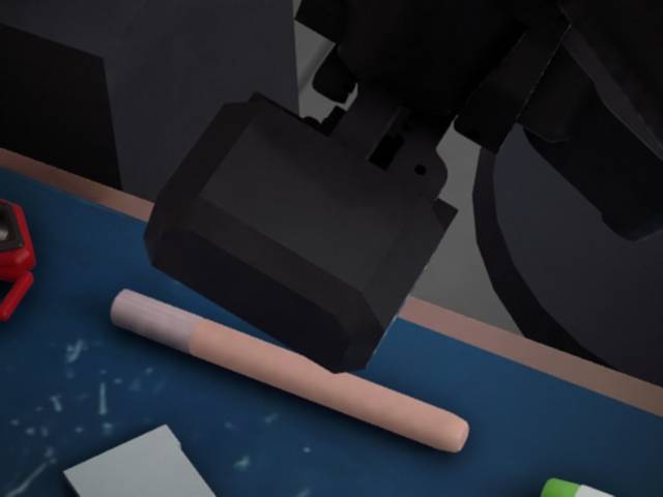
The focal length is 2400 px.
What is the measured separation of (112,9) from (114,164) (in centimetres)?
6.1

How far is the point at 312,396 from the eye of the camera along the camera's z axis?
2.430ft

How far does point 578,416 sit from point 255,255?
219 mm

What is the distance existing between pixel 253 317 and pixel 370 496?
172mm

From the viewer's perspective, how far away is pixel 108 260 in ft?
2.585

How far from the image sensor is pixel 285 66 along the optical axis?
1.020m

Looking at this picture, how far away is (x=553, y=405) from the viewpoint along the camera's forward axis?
29.27 inches

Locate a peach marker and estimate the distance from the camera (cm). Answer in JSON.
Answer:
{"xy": [438, 426], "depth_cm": 72.5}

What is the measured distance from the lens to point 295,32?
1915 millimetres

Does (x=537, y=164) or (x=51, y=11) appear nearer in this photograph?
(x=51, y=11)

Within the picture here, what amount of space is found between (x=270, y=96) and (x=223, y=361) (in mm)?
284

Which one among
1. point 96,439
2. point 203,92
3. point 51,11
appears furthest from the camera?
point 203,92

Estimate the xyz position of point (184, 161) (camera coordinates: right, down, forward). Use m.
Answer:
(-0.034, -0.021, 0.564)

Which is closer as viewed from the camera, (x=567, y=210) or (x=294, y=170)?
(x=294, y=170)

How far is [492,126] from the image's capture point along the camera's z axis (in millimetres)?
577

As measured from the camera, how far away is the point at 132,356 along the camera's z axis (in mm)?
761

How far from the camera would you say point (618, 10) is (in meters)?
0.491

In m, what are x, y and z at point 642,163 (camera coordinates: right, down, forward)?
(0.074, -0.020, 0.569)
